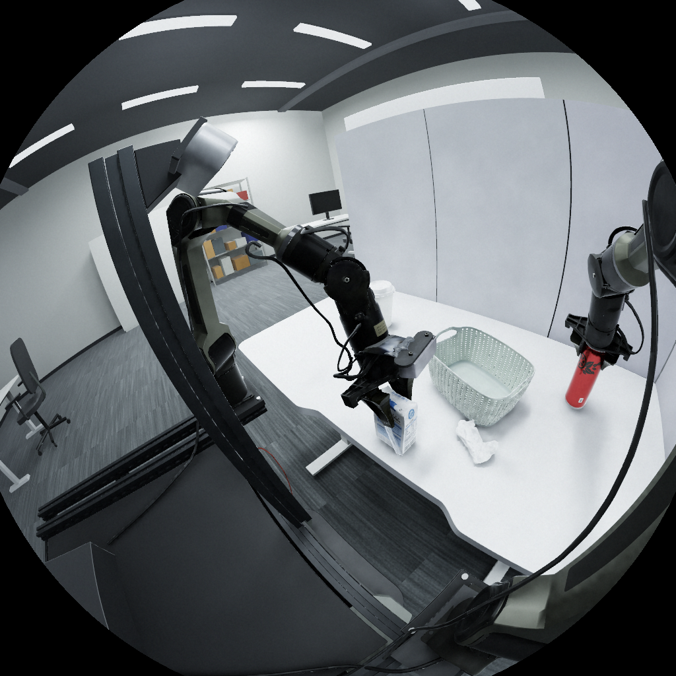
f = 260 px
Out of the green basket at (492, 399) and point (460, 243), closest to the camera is the green basket at (492, 399).
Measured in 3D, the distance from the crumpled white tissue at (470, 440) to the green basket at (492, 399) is 8 cm.
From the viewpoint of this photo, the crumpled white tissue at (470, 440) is 38 cm away.
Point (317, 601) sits 21 cm from the camera.
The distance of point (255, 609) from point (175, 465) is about 35 cm.
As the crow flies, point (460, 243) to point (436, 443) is 58 cm.
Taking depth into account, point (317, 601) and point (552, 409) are 54 cm apart.
